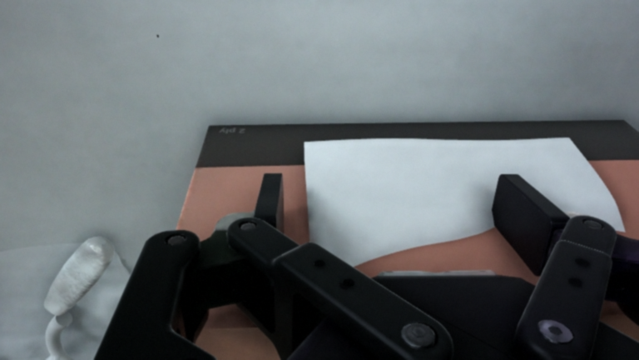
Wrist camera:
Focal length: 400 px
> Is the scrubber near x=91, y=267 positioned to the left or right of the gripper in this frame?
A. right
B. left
B.
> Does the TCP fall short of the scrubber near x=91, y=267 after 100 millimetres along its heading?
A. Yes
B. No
B.
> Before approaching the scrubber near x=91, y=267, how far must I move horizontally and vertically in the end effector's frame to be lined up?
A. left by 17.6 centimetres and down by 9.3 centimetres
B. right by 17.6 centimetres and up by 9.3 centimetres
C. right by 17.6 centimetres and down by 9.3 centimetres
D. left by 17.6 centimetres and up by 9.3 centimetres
A.
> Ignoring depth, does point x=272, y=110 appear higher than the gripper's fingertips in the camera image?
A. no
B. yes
B.
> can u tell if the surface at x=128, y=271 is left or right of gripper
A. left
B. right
A.
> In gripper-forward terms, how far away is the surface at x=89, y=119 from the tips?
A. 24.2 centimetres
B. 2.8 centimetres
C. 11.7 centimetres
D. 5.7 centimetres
D.
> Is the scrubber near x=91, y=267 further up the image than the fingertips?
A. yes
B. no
B.
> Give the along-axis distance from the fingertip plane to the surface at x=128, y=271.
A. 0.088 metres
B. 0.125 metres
A.
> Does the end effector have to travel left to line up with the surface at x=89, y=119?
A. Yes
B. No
A.
